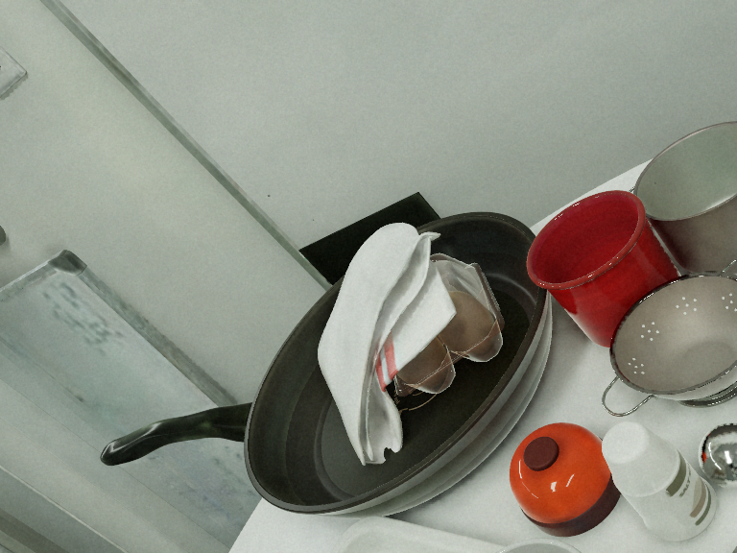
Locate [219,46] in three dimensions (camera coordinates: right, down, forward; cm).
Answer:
(-16.6, -25.5, 88.3)

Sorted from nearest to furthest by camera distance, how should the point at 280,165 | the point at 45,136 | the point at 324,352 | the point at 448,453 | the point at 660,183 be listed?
1. the point at 448,453
2. the point at 660,183
3. the point at 324,352
4. the point at 280,165
5. the point at 45,136

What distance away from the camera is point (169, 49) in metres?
0.90

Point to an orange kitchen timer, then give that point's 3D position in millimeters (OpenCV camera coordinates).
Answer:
(552,476), at (111, 121, 481)

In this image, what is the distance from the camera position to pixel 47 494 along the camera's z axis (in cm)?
123.3

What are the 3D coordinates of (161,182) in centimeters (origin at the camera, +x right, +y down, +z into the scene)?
(-27.5, -12.5, 106.0)

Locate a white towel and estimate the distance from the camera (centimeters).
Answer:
(372,322), 62.3 centimeters

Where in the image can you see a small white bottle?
(679, 493)

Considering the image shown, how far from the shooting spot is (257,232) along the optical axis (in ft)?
3.55

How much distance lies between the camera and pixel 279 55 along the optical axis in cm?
87.3

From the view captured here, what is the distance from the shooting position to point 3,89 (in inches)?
39.61

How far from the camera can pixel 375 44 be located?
0.84m

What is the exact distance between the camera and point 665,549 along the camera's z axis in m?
0.45

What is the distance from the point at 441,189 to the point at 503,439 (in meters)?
0.43

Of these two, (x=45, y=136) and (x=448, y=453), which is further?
(x=45, y=136)

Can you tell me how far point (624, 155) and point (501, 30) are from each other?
194mm

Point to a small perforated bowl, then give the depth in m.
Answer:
(682, 339), 0.528 m

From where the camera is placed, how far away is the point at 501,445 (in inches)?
22.95

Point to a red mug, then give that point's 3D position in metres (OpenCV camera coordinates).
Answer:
[611,236], at (0.183, -0.030, 0.598)

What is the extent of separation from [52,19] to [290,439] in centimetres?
56.6

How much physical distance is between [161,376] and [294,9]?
0.73 metres

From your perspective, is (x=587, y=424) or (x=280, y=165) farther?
(x=280, y=165)
